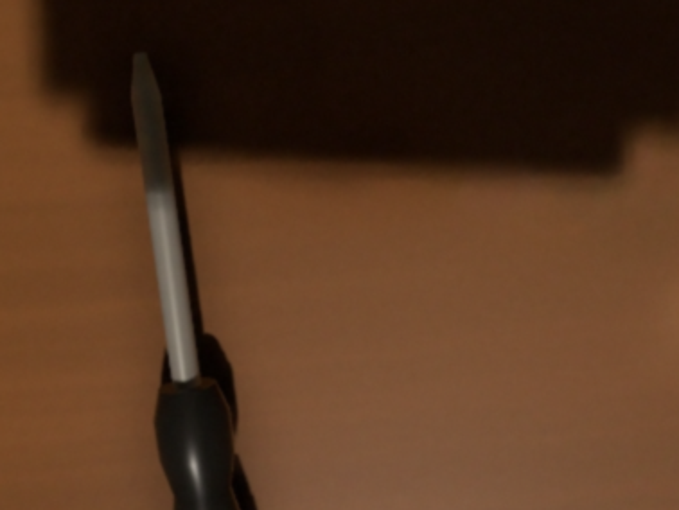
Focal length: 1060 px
How far away from the viewer does the screwdriver @ (x=189, y=440) sit? Tell me briefly. Roughly 17.5 cm from the viewpoint.
Camera-to-point (x=286, y=501) range? Tell me briefly. The camera is 19.0 cm from point (x=286, y=501).
Find the distance between point (x=70, y=356) and the camera. Tell me briefly. Roughly 18.8 cm from the viewpoint.
Could you estimate how far point (x=20, y=234) is from the camera? Tell me briefly. Around 18.4 cm.
